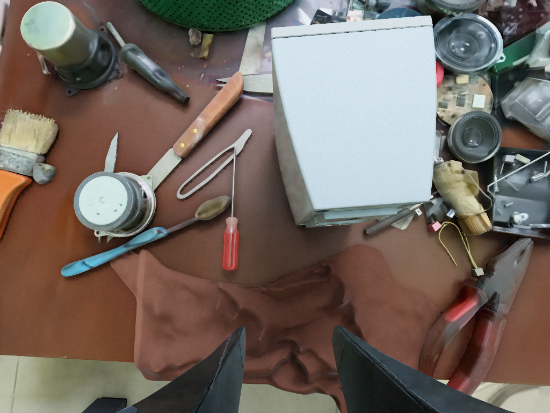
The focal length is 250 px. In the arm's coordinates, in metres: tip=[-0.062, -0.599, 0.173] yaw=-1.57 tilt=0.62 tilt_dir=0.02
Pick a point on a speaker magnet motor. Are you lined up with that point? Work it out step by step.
Speaker magnet motor: at (87, 56)
Where the gripper would land if it went straight down: (282, 267)
Gap right in the image: about -0.223 m
Gap up in the image: about 0.240 m
Image right, in the arm's axes = (cos(yaw), sin(yaw)) = (cos(-1.57), sin(-1.57)) = (0.001, -1.000)
Image up, in the arm's axes = (-sin(yaw), cos(yaw)) = (1.000, 0.001)
Move = gap right * image right + gap up * image up = -0.223 * (0.001, -1.000) + 0.240 * (1.000, 0.001) = (0.240, 0.223) m
New position = tip + move = (-0.062, -0.599) + (0.240, 0.223) = (0.178, -0.376) m
Distance to move = sqrt(0.240^2 + 0.223^2) = 0.328 m
Lined up (within 0.02 m)? 0.328 >= 0.02, so no
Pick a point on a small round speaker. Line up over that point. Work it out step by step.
Small round speaker: at (94, 207)
Where the gripper would land if it went straight down: (282, 267)
Gap right in the image: about -0.193 m
Gap up in the image: about 0.065 m
Image right, in the arm's axes = (cos(yaw), sin(yaw)) = (cos(-1.57), sin(-1.57)) = (0.001, -1.000)
Image up, in the arm's axes = (-sin(yaw), cos(yaw)) = (1.000, 0.001)
Move = gap right * image right + gap up * image up = -0.193 * (0.001, -1.000) + 0.065 * (1.000, 0.001) = (0.065, 0.193) m
New position = tip + move = (-0.062, -0.599) + (0.065, 0.193) = (0.003, -0.406) m
Distance to move = sqrt(0.065^2 + 0.193^2) = 0.204 m
Lined up already (within 0.02 m)? 0.204 >= 0.02, so no
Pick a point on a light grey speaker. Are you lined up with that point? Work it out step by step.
Light grey speaker: at (349, 123)
Where the gripper would land if it went straight down: (282, 267)
Gap right in the image: about 0.037 m
Gap up in the image: about 0.104 m
Image right, in the arm's axes = (cos(yaw), sin(yaw)) = (cos(-1.57), sin(-1.57)) = (0.001, -1.000)
Image up, in the arm's axes = (-sin(yaw), cos(yaw)) = (1.000, 0.001)
Move = gap right * image right + gap up * image up = 0.037 * (0.001, -1.000) + 0.104 * (1.000, 0.001) = (0.104, -0.037) m
New position = tip + move = (-0.062, -0.599) + (0.104, -0.037) = (0.042, -0.636) m
Distance to move = sqrt(0.104^2 + (-0.037)^2) = 0.110 m
Lined up (within 0.02 m)? 0.110 >= 0.02, so no
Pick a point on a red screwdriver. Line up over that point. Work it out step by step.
Red screwdriver: at (232, 247)
Where the gripper would land if it went straight down: (282, 267)
Gap right in the image: about -0.056 m
Gap up in the image: about 0.023 m
Image right, in the arm's axes = (cos(yaw), sin(yaw)) = (cos(-1.57), sin(-1.57)) = (0.001, -1.000)
Image up, in the arm's axes = (-sin(yaw), cos(yaw)) = (1.000, 0.001)
Move = gap right * image right + gap up * image up = -0.056 * (0.001, -1.000) + 0.023 * (1.000, 0.001) = (0.023, 0.056) m
New position = tip + move = (-0.062, -0.599) + (0.023, 0.056) = (-0.039, -0.543) m
Distance to move = sqrt(0.023^2 + 0.056^2) = 0.061 m
Lined up already (within 0.02 m)? 0.061 >= 0.02, so no
